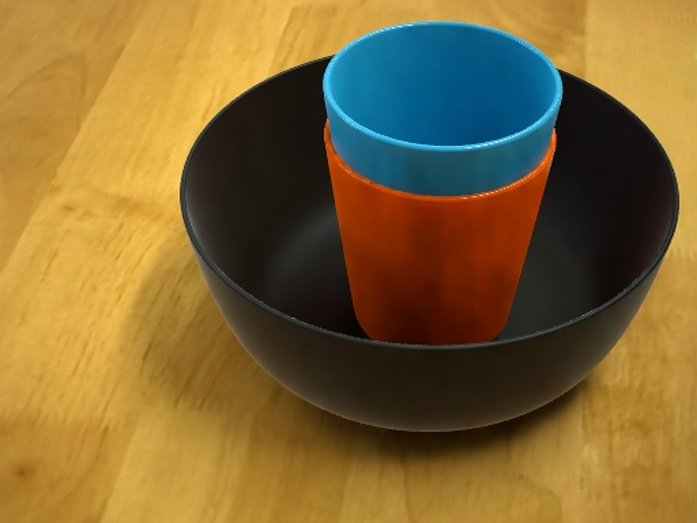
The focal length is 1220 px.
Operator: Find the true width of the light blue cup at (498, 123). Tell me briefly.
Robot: Probably around 72 mm.
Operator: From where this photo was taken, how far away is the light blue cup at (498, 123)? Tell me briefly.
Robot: The camera is 430 mm from the light blue cup at (498, 123).
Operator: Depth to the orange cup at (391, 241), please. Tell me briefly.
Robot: 395 mm, roughly.
